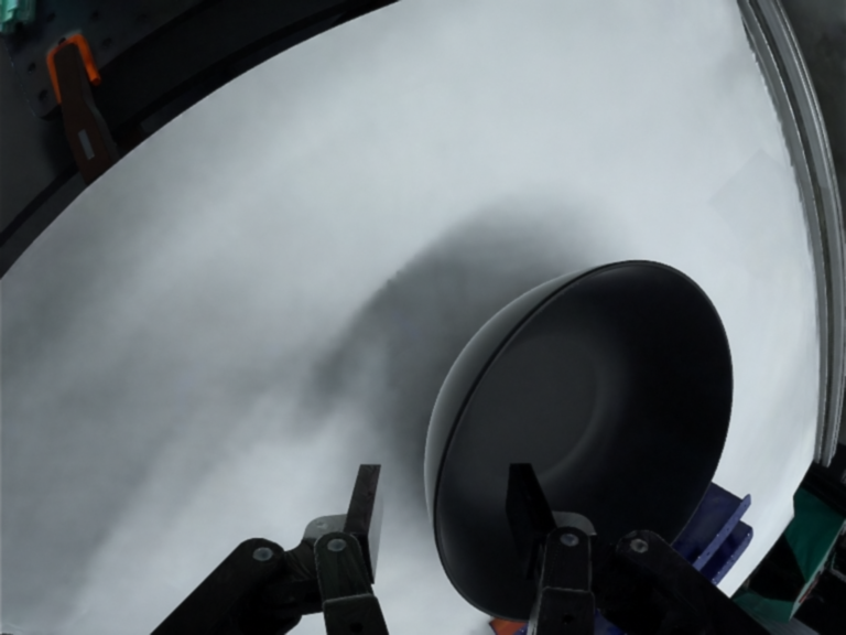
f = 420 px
[request] How far does the surface at (255, 337) sit to either side of the jaws?
[reply] 7.3 cm to the left
[request] With respect to the TCP, which is closer, the surface at (412, 622) or the surface at (46, 122)?
[reply] The surface at (412, 622)
[request] For the surface at (255, 337), give the up-or-down offset from the gripper's boresight in the wrist image.
[reply] 4.7 cm up
[request] fingertips to the surface at (255, 337), forward component along the approach axis only?
[reply] About 2.3 cm
